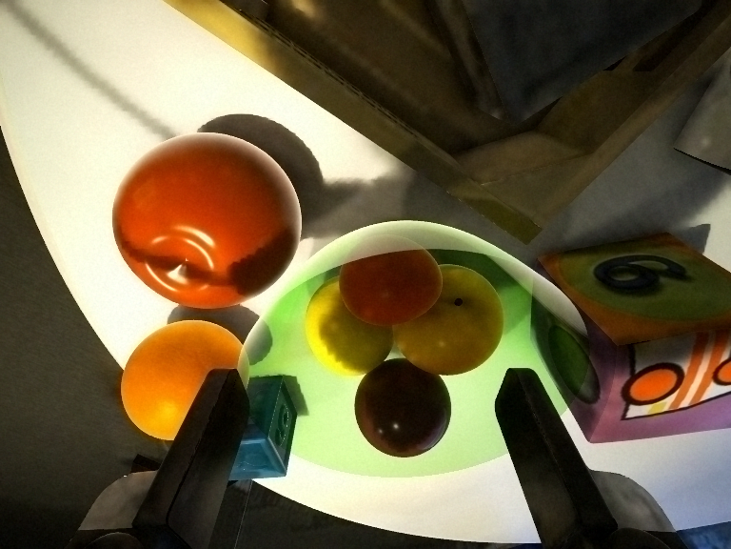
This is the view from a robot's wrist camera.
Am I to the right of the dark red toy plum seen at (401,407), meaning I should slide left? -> no
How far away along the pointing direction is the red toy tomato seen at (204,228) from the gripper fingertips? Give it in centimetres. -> 3.1 cm
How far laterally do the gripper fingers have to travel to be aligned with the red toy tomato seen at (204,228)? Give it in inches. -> 2.3 in to the left
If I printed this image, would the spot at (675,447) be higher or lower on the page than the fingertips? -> lower
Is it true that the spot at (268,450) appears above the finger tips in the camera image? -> no
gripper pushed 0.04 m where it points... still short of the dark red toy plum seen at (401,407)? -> no
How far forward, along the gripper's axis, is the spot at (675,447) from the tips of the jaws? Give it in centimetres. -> 9.8 cm
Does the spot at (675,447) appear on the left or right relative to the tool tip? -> right
